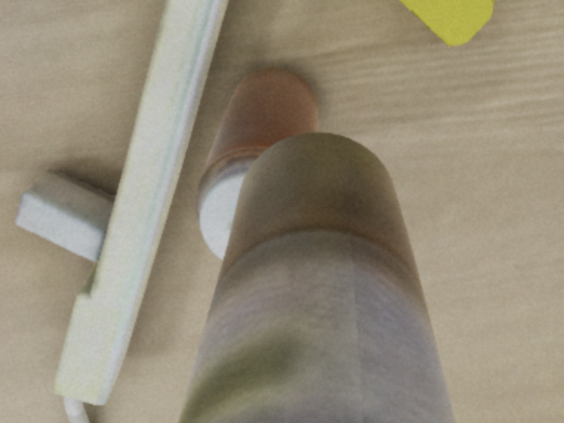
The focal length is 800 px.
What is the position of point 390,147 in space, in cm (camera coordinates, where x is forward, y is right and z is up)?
(45.2, 6.1, 3.6)

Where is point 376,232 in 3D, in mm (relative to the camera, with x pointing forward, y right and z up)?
(174, 21, -5)

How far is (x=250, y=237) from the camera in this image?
0.18 m

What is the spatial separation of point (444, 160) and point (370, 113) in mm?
51

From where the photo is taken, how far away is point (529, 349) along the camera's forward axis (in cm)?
50.1

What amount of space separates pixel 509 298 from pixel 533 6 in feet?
0.58

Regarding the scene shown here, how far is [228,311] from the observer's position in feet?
0.49

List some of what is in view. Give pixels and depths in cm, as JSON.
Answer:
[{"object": "white power strip", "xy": [133, 209], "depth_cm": 41.9}, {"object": "yellow toy brick", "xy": [453, 17], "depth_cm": 36.4}]

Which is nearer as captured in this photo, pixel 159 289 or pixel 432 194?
pixel 432 194

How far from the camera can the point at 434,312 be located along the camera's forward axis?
493 millimetres

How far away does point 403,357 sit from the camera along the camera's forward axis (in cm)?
13.0

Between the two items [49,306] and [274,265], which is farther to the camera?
[49,306]

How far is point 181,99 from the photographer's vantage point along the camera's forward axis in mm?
395

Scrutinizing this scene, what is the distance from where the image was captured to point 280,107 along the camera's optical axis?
36.9 cm

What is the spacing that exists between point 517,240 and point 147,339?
235mm

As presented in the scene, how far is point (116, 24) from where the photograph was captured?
0.43 meters

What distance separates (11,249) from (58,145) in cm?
7.5

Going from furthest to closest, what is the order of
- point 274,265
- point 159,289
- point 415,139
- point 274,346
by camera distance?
point 159,289
point 415,139
point 274,265
point 274,346
